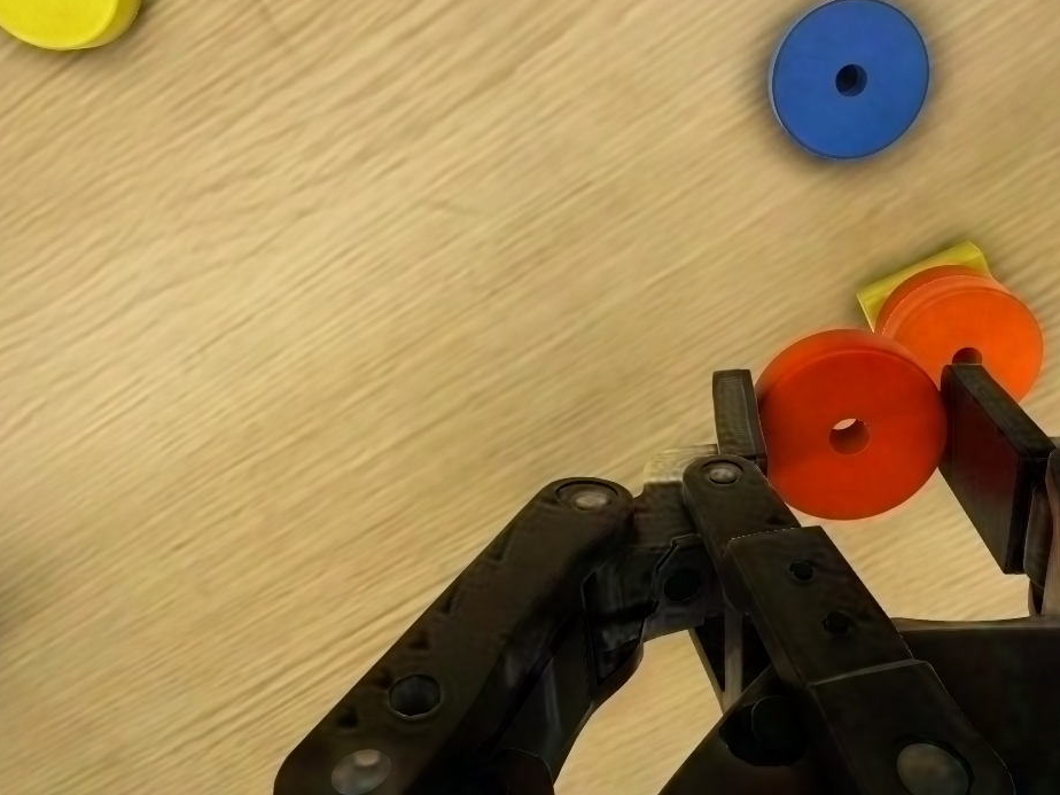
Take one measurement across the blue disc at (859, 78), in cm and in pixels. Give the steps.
Real size: about 3.7 cm
Edge pixels: (768, 78), (929, 78)
Apparent size = 929 - 768 = 161 px
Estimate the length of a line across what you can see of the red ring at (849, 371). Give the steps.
Real size: about 3.7 cm
Edge pixels: (839, 329), (867, 517)
Apparent size = sqrt((867 - 839)^2 + (517 - 329)^2) = 190 px
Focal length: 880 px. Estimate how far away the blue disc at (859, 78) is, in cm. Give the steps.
Distance = focal length * real size / apparent size = 880 * 3.7 / 161 = 20.2 cm
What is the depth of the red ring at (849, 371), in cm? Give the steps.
Distance = focal length * real size / apparent size = 880 * 3.7 / 190 = 17.1 cm
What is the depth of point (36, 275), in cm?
23.7
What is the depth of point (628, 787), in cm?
30.3
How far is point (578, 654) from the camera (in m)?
0.106
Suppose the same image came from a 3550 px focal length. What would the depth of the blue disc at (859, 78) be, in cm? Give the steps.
Distance = focal length * real size / apparent size = 3550 * 3.7 / 161 = 81.6 cm
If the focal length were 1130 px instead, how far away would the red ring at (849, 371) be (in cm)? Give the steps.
Distance = focal length * real size / apparent size = 1130 * 3.7 / 190 = 22.0 cm
